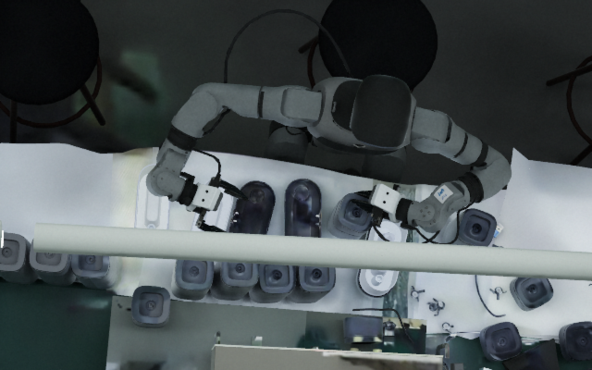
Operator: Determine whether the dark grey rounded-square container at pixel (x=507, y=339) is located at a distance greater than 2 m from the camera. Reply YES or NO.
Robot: YES
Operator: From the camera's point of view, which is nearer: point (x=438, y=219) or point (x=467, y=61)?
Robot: Point (x=438, y=219)
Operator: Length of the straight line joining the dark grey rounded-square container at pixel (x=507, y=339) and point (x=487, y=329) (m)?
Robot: About 0.05 m
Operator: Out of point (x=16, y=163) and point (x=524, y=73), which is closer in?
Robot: Point (x=16, y=163)
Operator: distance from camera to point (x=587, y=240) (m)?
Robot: About 3.22 m
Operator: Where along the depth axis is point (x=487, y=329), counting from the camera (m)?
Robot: About 3.11 m
